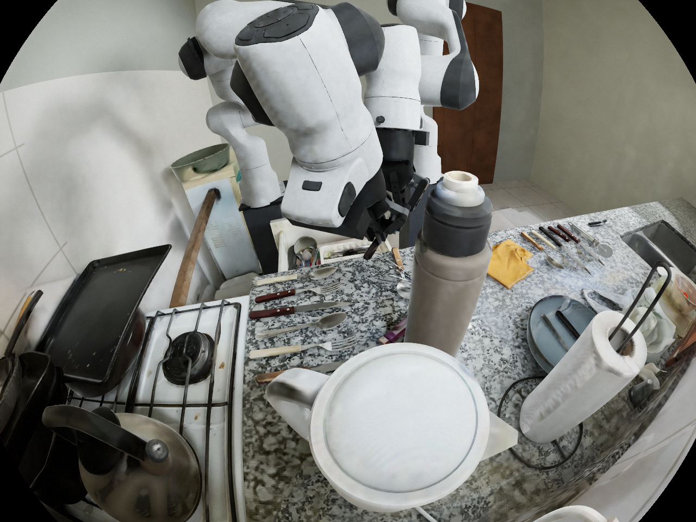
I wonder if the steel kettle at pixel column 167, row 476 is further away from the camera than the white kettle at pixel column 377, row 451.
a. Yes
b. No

a

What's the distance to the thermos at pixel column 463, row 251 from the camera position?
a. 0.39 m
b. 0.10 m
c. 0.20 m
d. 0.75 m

c

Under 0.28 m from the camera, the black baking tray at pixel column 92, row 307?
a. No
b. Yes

a

